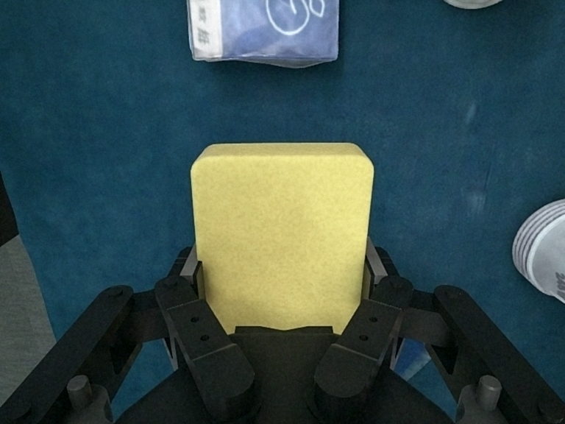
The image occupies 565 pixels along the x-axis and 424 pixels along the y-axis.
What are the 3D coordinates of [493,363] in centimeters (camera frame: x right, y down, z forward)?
(5.8, 4.2, 10.1)

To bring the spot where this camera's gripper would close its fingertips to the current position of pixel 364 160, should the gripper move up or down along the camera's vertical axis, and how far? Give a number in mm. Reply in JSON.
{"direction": "up", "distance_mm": 40}

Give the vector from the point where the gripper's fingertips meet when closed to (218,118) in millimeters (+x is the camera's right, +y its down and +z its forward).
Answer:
(-44, -83, 68)

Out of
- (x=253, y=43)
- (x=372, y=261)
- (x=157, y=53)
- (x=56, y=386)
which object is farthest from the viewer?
(x=157, y=53)

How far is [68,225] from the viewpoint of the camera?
28.1 cm

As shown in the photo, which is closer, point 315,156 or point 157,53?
point 315,156

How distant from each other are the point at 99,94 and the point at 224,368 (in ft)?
0.72

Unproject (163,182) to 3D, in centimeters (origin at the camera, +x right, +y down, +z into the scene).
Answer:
(-8.6, -2.1, 26.8)

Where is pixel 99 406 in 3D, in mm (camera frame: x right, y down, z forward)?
(-48, 51, 97)

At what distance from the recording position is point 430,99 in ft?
0.80

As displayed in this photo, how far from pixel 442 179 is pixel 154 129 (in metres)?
0.21

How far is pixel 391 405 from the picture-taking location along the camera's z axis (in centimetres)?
9.0

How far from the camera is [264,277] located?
15.7 centimetres

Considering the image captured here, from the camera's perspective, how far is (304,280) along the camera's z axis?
0.517 ft

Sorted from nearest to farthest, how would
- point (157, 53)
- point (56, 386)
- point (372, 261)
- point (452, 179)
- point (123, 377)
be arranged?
point (56, 386) < point (123, 377) < point (372, 261) < point (157, 53) < point (452, 179)

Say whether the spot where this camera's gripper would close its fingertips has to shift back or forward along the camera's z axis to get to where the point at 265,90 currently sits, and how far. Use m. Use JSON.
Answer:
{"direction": "forward", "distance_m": 0.061}

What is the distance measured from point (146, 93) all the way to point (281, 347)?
0.658 ft

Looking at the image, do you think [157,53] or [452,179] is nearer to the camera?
[157,53]

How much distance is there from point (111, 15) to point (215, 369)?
22.7 cm

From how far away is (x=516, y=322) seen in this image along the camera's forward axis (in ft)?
1.03

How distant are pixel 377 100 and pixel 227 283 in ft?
0.53

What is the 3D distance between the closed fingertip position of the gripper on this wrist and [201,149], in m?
0.12

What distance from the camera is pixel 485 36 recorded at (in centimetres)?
23.0

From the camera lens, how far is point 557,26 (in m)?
0.23

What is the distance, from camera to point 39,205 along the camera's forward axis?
275 mm

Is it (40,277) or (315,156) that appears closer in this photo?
(315,156)

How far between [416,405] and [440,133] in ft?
0.68
